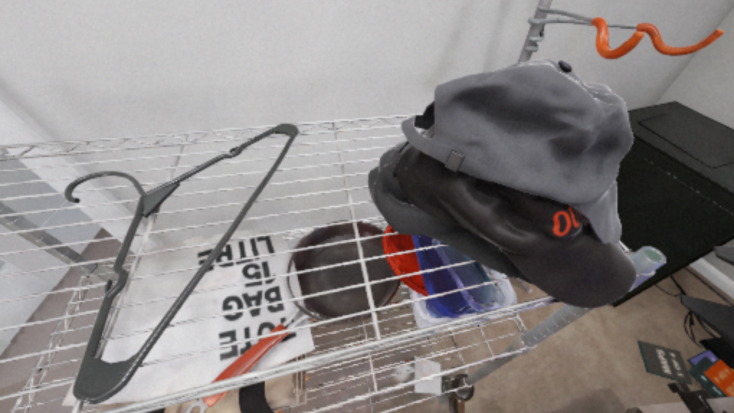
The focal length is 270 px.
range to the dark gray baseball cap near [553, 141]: 21.6 cm
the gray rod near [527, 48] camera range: 66.3 cm
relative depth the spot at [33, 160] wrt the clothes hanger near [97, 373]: 39.5 cm
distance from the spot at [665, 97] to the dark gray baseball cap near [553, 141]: 192.6 cm
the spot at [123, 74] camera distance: 59.9 cm
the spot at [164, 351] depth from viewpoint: 50.8 cm
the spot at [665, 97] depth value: 131.2 cm
